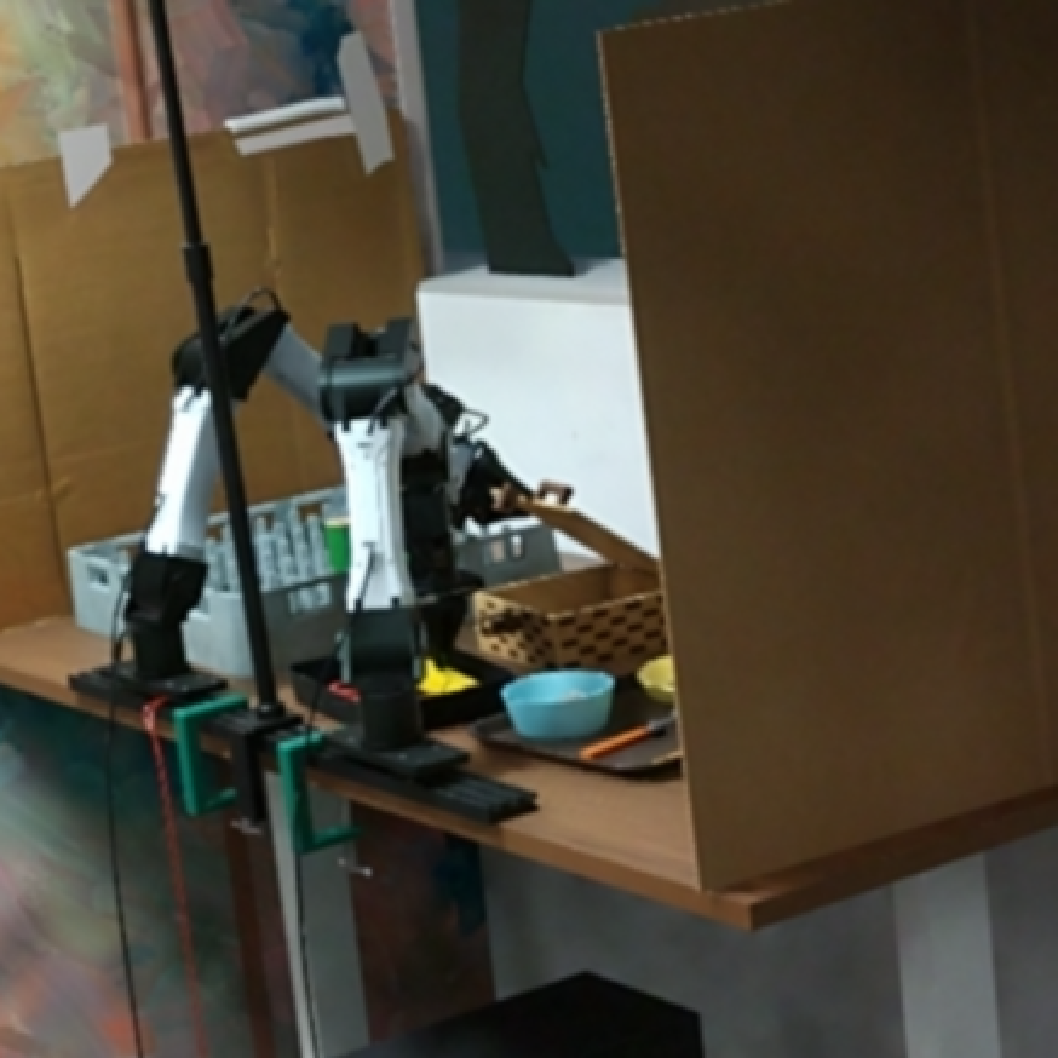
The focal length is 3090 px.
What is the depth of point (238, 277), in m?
4.259
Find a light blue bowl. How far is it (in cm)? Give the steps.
Pixel: (594, 708)
Opposite edges: (509, 711), (609, 702)
Size in pixels = sqrt((609 - 509)^2 + (711 - 702)^2) = 100 px
True size: about 10.7 cm
Depth = focal length * true size / size in pixels = 3090 * 10.7 / 100 = 330.6 cm
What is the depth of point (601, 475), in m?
4.111
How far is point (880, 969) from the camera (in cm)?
383.6
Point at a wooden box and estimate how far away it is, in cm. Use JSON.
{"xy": [616, 630], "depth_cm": 358.6}
